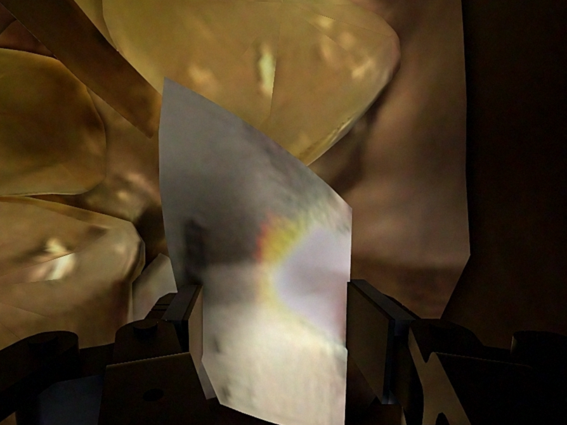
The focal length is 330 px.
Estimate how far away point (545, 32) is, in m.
0.144
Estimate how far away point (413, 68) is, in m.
0.177
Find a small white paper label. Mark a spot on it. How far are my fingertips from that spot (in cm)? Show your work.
Where the fingertips would meet: at (274, 311), depth ≈ 11.0 cm
Small white paper label: at (283, 368), depth ≈ 10.6 cm
Ahead = object depth − fingertip depth = 10.6 − 11.0 = -0.4 cm
Right of the fingertips ≈ 0.2 cm
Down from the fingertips ≈ 1.8 cm
Straight-line distance = √(ahead² + right² + down²) = √((-0.4)² + 0.2² + 1.8²) = 1.9 cm
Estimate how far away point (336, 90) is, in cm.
16.0
